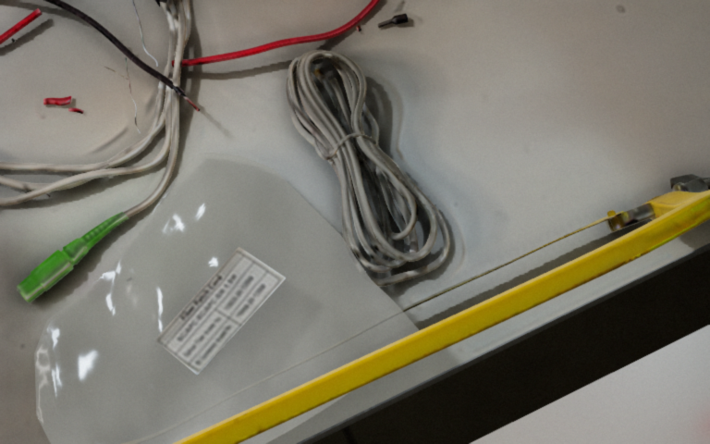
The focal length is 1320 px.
need distance the white fibre cable coil seen at [67, 259] to the black wire seen at [132, 57] 9.9 cm
Out of the spot at pixel [485, 385] and the black wire seen at [132, 57], which is closer in? the black wire seen at [132, 57]
If you stretched a string from the spot at pixel [534, 159] straight to the spot at pixel [617, 351], how long would it be? 76.4 cm
Report the depth value at the white fibre cable coil seen at [67, 259]. 59.4 cm
Which sits in front relative to the camera, the spot at pixel [617, 351] or the spot at pixel [26, 34]? the spot at pixel [26, 34]
How far does the spot at pixel [593, 6] lie from the point of view of this shot? 63.5 cm
How distant is the spot at pixel [446, 126] from the spot at pixel [384, 223]? 5.8 cm
